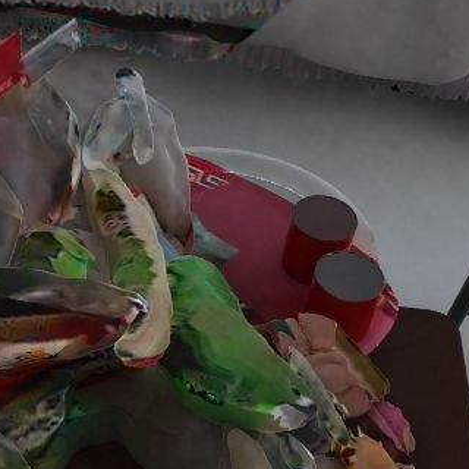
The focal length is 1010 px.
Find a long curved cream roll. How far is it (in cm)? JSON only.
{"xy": [144, 343], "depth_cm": 75.4}
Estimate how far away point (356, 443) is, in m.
0.844
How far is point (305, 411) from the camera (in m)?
0.789
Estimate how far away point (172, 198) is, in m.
1.015
